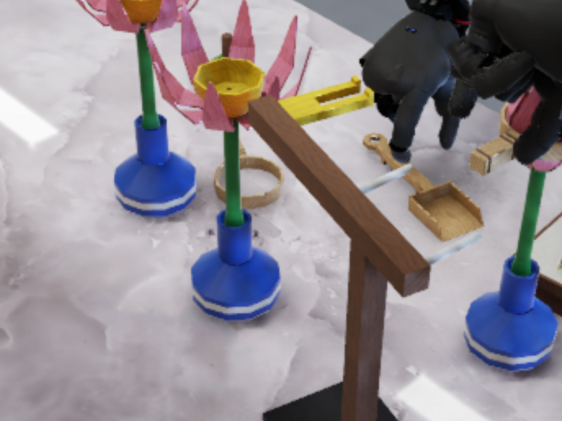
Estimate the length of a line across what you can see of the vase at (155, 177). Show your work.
Physical size: about 9.4 cm
Endpoints: (155, 128), (155, 216)
Size in pixels = 216 - 128 = 88 px
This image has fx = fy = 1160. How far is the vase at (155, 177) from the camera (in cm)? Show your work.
Depth = focal length * physical size / size in pixels = 1160 * 9.4 / 88 = 123.9 cm
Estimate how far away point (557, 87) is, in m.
0.811
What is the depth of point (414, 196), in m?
1.238
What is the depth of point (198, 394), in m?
1.031
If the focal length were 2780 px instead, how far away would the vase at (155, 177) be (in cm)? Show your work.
Depth = focal length * physical size / size in pixels = 2780 * 9.4 / 88 = 297.0 cm
